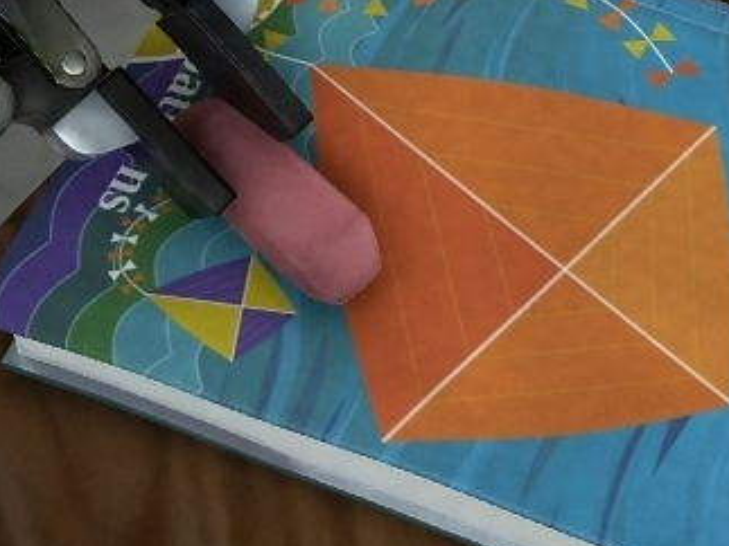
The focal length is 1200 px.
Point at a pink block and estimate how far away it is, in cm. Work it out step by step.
Pixel: (319, 224)
Edge pixels: (186, 108), (364, 286)
Apparent span = √((364 − 186)² + (286 − 108)²) = 252 px
Physical span ≈ 5.9 cm
Depth = focal length × physical span / apparent span = 1200 × 5.9 / 252 = 28.1 cm
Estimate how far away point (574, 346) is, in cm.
26.6
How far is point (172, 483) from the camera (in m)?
0.279
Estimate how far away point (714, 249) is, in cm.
28.2
